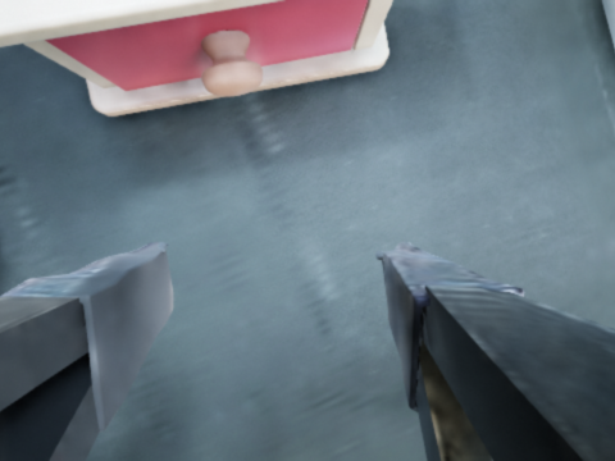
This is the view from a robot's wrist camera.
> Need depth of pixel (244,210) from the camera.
9.6 inches
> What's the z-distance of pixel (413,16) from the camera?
9.4 inches
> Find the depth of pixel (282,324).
9.7 inches
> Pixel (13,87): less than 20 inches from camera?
yes
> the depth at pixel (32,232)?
9.5 inches
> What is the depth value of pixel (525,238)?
9.7 inches
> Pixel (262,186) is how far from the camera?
9.6 inches
